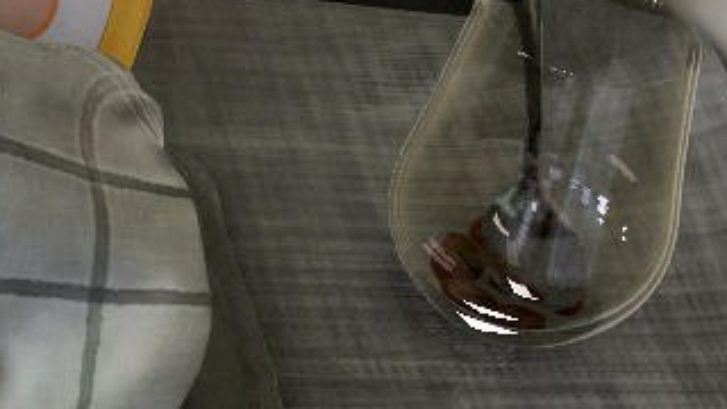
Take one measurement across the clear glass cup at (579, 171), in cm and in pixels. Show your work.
Physical span ≈ 8.6 cm
Edge pixels: (429, 98), (679, 221)
Span in the image = sqrt((679 - 429)^2 + (221 - 98)^2) = 279 px
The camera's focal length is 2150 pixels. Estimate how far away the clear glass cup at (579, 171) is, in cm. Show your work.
Depth = focal length * physical span / span in the image = 2150 * 8.6 / 279 = 66.3 cm
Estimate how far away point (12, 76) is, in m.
0.595
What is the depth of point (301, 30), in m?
0.816
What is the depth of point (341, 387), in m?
0.650
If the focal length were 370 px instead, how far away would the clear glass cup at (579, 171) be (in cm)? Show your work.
Depth = focal length * physical span / span in the image = 370 * 8.6 / 279 = 11.4 cm
